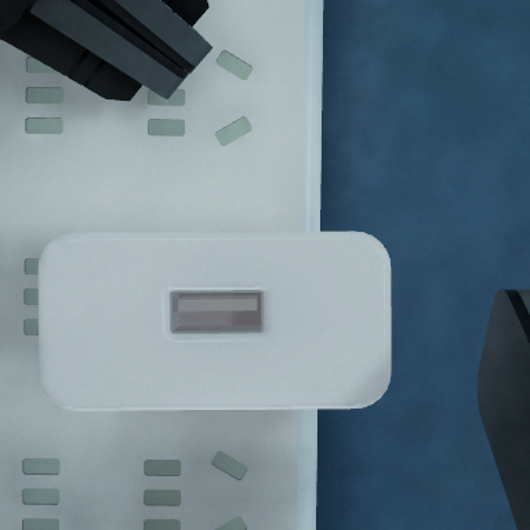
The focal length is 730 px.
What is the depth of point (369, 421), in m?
0.185
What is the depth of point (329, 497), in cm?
18.6
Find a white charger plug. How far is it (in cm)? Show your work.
Location: (309, 309)
Edge pixels: (38, 321), (390, 321)
Size in pixels = 390 - 38 = 352 px
Real size ≈ 5.0 cm
Distance = focal length × real size / size in pixels = 730 × 5.0 / 352 = 10.4 cm
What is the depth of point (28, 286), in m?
0.155
